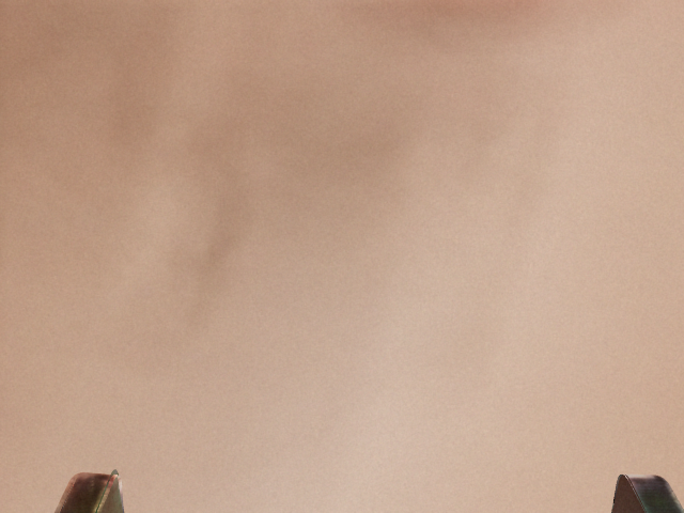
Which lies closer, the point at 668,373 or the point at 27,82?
the point at 27,82

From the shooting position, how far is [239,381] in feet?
0.891

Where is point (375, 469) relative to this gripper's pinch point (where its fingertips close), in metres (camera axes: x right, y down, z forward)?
(0.006, 0.039, 0.135)

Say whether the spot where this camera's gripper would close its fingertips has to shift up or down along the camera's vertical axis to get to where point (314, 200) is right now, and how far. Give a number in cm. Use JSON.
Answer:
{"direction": "up", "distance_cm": 6.2}

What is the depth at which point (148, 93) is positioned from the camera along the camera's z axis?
0.266m

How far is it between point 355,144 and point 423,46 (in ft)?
0.146

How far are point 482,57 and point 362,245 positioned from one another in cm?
8.3

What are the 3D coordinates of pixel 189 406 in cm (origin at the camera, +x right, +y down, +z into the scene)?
(-5.6, 5.5, 27.0)

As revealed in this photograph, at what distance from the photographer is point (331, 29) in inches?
10.67

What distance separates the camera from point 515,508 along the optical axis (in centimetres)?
28.1

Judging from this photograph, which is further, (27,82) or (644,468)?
(644,468)

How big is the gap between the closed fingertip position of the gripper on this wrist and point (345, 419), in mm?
135

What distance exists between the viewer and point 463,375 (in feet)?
0.913

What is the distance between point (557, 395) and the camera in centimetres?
28.1

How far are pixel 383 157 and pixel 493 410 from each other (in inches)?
4.11

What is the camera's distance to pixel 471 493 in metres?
0.280

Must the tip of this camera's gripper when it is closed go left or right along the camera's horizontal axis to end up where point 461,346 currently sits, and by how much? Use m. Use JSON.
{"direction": "right", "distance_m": 0.039}

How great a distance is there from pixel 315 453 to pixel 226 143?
0.391 feet

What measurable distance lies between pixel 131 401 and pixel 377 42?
16.0 centimetres

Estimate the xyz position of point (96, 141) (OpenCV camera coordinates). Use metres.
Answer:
(-0.088, -0.041, 0.265)

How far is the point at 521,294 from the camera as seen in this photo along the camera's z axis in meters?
0.279

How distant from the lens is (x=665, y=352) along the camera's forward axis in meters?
0.285

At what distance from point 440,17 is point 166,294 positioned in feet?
0.472

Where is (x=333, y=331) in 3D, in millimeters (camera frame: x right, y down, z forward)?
(-3, 28, 274)
